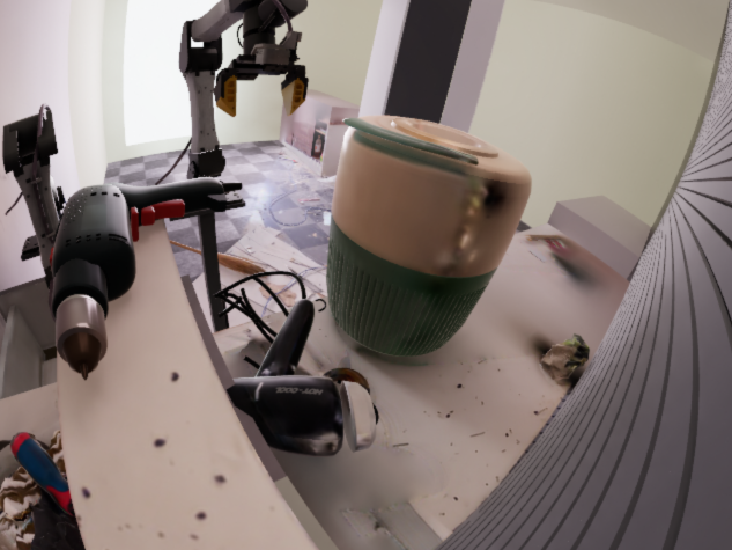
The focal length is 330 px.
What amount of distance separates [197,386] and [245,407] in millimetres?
92

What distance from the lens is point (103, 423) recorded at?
13.3 centimetres

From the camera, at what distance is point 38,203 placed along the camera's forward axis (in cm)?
29.0

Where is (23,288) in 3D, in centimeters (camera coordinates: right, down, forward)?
(-71.5, 2.8, 40.7)

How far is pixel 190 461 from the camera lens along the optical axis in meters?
0.136

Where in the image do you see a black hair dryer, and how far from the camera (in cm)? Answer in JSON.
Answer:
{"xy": [295, 402], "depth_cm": 25.3}

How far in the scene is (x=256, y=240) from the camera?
6.568ft

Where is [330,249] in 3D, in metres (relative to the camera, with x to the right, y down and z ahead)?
(-0.052, -0.037, 0.473)

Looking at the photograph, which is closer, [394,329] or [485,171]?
[485,171]

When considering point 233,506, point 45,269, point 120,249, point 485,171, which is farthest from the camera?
point 45,269

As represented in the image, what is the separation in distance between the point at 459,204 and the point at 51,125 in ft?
1.915

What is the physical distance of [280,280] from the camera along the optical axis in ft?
5.621

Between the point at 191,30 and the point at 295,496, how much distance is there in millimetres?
835

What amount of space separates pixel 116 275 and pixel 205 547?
0.614 ft

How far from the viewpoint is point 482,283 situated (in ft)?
1.371

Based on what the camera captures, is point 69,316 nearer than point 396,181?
Yes

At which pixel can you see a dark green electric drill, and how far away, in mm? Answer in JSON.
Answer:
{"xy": [111, 222], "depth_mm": 200}

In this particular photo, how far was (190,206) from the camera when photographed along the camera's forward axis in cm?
32.3

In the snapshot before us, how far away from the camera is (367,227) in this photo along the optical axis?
374mm
